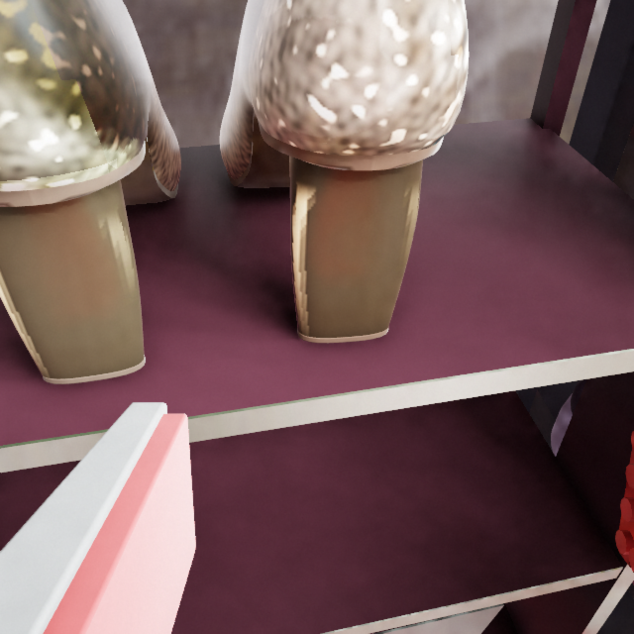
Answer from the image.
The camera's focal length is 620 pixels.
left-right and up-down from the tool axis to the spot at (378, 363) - 0.7 cm to the right and 2.1 cm down.
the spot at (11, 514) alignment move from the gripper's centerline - 17.6 cm to the left and 14.9 cm down.
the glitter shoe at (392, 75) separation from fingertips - 7.7 cm.
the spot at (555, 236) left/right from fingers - 8.2 cm to the right.
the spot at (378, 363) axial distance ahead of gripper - 10.0 cm.
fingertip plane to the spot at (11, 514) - 20.9 cm.
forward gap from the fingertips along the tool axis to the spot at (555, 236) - 16.5 cm.
